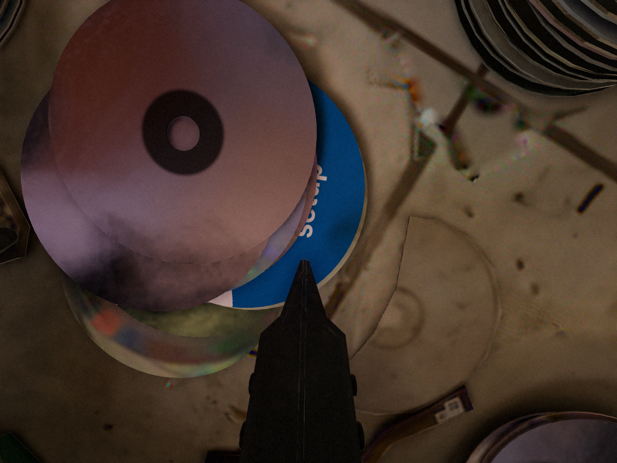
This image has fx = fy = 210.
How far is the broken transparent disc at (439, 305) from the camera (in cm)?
12.2
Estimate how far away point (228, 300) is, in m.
0.107
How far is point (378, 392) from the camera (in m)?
0.121
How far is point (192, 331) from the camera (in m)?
0.114
